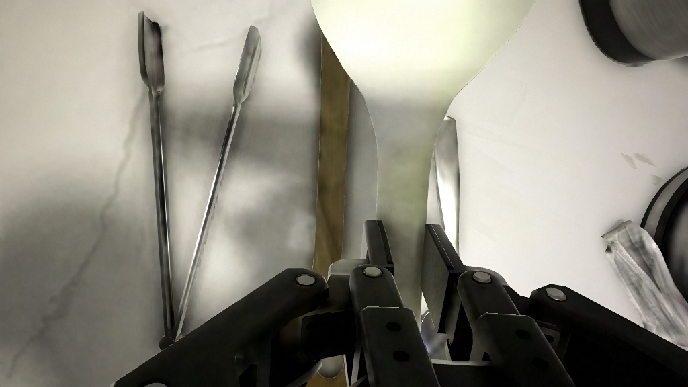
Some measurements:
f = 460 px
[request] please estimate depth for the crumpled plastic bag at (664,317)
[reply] 0.360 m
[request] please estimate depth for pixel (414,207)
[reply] 0.167 m
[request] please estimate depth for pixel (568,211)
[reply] 0.371 m
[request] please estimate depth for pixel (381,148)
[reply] 0.174 m
